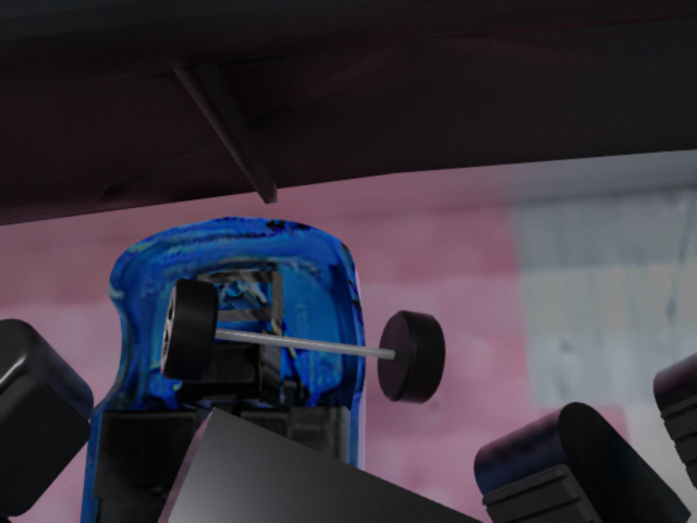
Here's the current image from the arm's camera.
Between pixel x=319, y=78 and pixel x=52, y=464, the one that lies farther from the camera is pixel x=319, y=78.
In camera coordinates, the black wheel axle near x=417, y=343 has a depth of 14.4 cm.
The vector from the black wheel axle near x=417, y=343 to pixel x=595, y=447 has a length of 4.2 cm.
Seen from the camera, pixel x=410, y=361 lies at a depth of 14.4 cm.
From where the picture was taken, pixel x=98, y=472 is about 13.9 cm away.
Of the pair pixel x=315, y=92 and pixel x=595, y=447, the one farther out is pixel x=315, y=92.
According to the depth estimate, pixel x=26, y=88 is 13.2 cm from the camera.
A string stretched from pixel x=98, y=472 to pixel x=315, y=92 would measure 8.7 cm.
